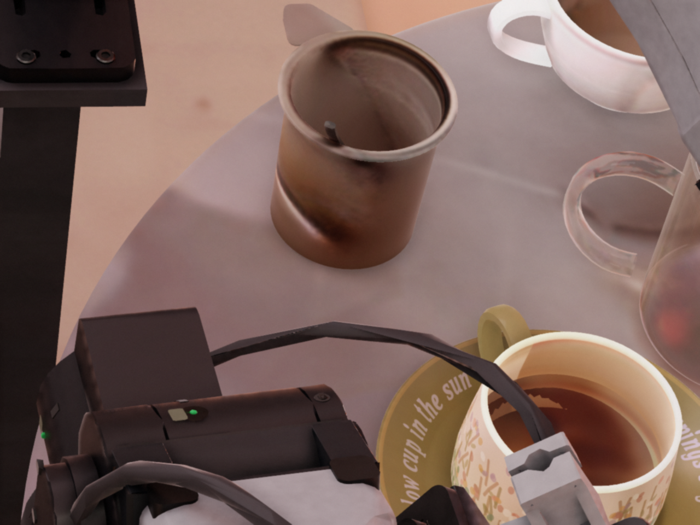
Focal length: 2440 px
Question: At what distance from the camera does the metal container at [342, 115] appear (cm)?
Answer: 118.8 cm

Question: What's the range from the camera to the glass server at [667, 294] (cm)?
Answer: 113.4 cm

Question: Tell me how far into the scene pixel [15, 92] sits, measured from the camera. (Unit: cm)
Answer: 119.8 cm

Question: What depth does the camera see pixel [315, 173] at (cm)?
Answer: 112.5 cm

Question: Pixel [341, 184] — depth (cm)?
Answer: 112.3 cm

